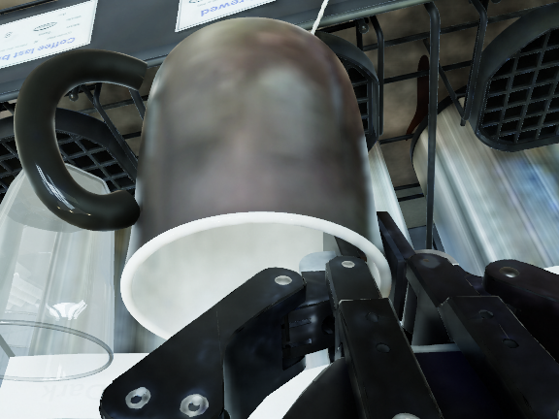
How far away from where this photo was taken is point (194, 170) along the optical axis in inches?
4.95

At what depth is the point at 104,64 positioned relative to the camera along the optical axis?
16.0 centimetres

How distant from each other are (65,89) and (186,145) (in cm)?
4.9

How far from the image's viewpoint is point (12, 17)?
1.032 ft

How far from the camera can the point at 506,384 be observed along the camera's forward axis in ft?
0.26

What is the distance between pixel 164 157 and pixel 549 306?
0.11 metres

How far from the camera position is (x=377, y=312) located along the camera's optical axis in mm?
97

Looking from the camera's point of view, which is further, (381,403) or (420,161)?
(420,161)

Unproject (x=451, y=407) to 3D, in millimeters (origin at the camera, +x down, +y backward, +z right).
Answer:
(35, -83, 30)

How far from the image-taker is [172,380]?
0.09 m

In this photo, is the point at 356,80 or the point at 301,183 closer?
the point at 301,183

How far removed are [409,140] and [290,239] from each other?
1.019 ft

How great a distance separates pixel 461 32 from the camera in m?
0.38

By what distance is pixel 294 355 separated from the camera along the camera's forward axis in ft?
0.40

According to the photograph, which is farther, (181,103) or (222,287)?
(222,287)

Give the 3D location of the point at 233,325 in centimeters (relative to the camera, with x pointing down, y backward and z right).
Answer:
(2.5, -10.2, -1.0)

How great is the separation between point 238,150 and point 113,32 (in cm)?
19.5

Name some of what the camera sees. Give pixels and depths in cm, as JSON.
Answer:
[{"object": "clear plastic container", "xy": [16, 306], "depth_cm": 22.2}, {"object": "black mug", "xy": [292, 117], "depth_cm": 13.7}]
